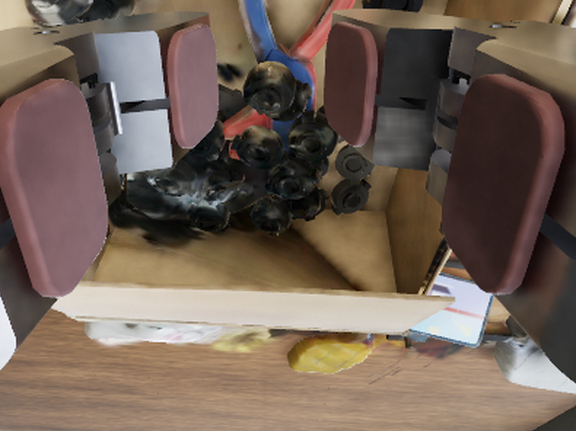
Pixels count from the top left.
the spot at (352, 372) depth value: 79.7cm
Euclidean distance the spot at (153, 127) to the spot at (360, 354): 66.2cm
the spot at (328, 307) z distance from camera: 28.8cm
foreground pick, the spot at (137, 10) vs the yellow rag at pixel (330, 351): the spot at (137, 10)
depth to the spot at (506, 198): 6.0cm
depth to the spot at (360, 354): 70.5cm
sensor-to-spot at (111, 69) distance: 9.4cm
